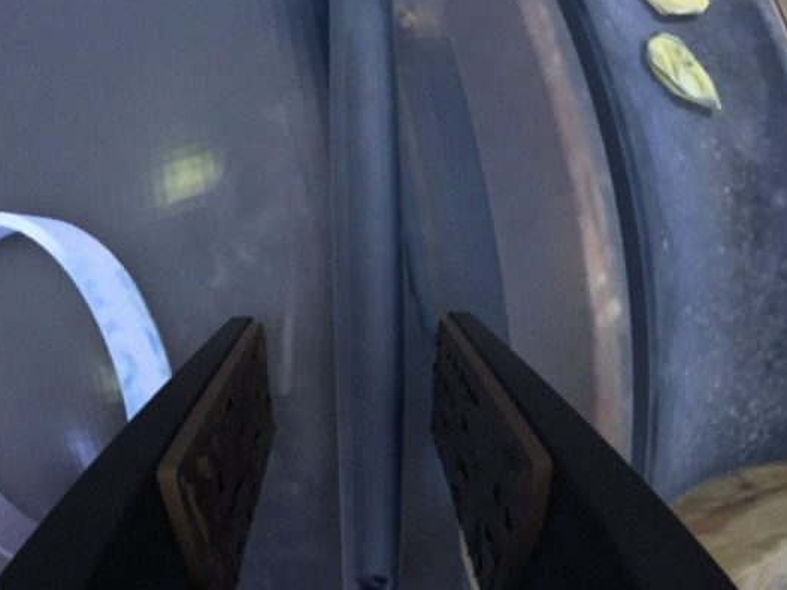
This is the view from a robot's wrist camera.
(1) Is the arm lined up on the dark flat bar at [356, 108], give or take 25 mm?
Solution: no
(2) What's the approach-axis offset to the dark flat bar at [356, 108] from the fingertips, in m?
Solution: approx. 0.010 m
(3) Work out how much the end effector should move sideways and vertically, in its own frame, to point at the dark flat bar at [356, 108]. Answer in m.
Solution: right by 0.001 m; up by 0.051 m
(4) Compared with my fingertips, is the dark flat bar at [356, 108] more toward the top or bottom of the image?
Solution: top
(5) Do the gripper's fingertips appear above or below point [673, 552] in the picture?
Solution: above
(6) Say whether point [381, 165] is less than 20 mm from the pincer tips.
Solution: no
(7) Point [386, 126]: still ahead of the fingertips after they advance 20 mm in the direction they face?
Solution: no
